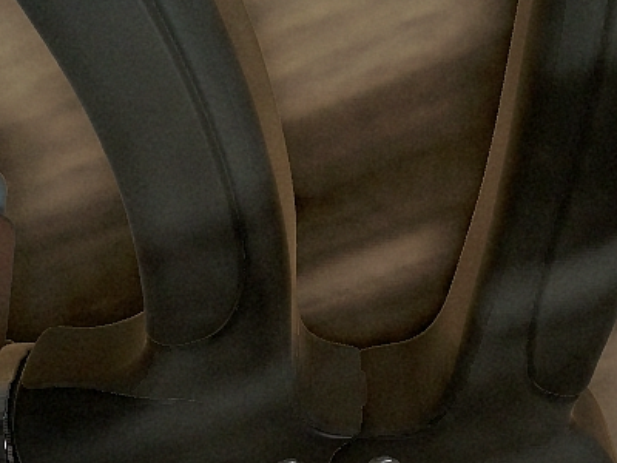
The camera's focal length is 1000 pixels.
Distance between the surface at (x=101, y=68) and the surface at (x=79, y=456) please
Tell me briefly. Around 5.7 centimeters.
How much is the distance from the surface at (x=239, y=314) to the surface at (x=209, y=19)? Answer in a sentence. They're about 3.6 centimeters apart.
Please tell me the depth of the surface at (x=209, y=19) as seen from the camera. Tell me briefly. Approximately 10.0 centimeters.
how far away is the surface at (x=104, y=426) from the camera in this shot
Tell me briefly. About 13.1 centimeters.
